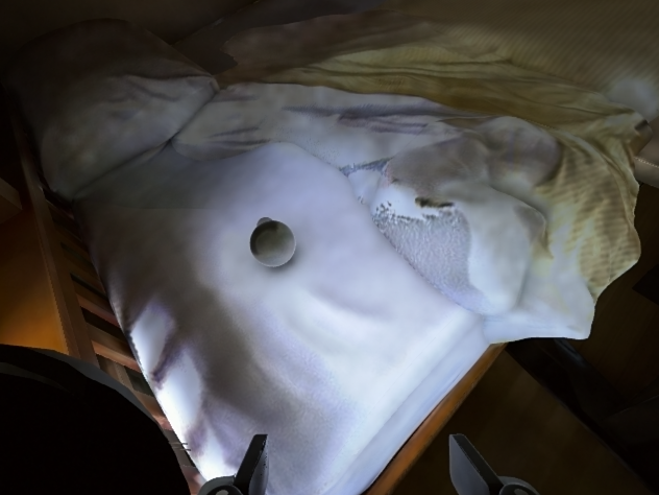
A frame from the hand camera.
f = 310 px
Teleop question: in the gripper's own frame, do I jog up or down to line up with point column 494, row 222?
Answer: up
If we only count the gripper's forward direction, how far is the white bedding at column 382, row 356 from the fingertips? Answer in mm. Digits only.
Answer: 171
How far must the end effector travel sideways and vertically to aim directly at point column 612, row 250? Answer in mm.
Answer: 282 to the right, then 108 up
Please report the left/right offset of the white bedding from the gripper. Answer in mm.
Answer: 42 to the right
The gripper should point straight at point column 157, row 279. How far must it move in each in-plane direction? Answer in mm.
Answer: 273 to the left, then 73 up
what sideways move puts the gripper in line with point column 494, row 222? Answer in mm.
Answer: 148 to the right
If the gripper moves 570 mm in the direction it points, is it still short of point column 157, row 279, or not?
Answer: No.
